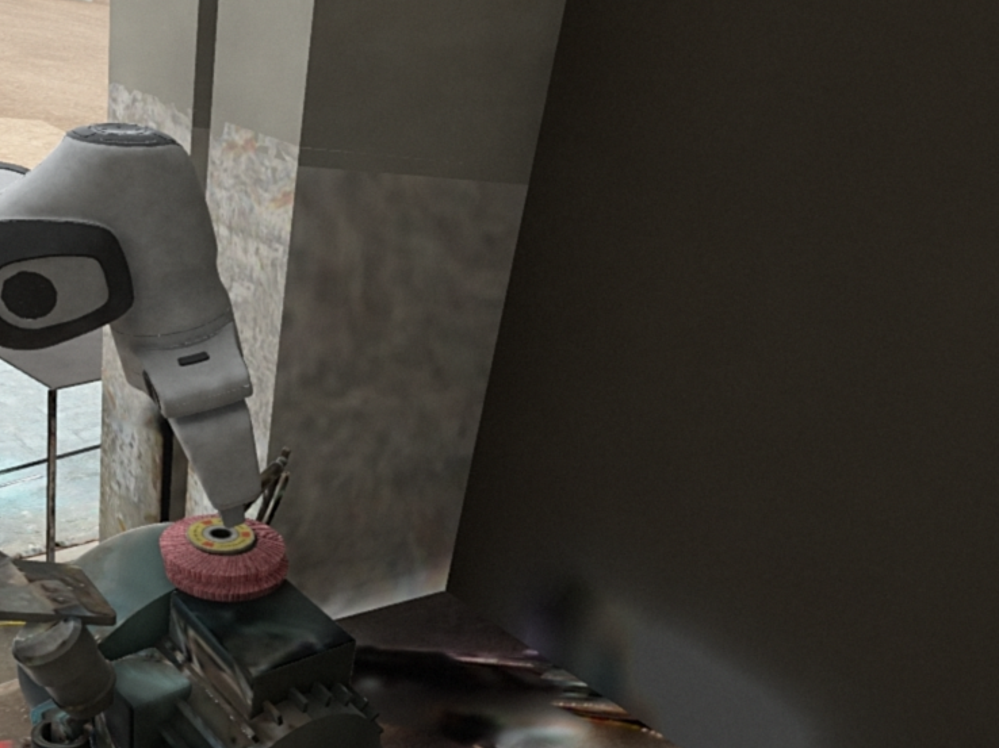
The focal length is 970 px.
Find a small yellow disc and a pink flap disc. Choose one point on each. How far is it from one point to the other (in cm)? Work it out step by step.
Small yellow disc: pixel (194, 533), depth: about 82.3 cm
Pink flap disc: pixel (265, 559), depth: about 81.9 cm
Difference across the image: about 6.5 cm
Depth difference = 82.3 - 81.9 = 0.4 cm
Distance = sqrt(difference across the image^2 + depth difference^2) = sqrt(6.5^2 + 0.4^2) = 6.5 cm
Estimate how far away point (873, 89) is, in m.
0.831
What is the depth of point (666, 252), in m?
0.991
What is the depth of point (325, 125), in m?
0.895
